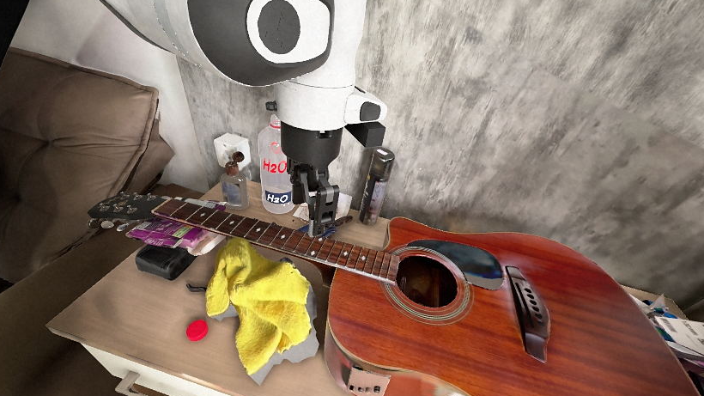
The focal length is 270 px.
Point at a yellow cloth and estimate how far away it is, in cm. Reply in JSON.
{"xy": [280, 331], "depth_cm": 41.2}
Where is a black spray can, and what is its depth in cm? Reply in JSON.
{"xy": [371, 216], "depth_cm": 66.6}
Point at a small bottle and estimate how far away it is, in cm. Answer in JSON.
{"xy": [235, 187], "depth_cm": 61.6}
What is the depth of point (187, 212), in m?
0.498
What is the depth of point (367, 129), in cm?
31.8
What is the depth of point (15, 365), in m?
0.547
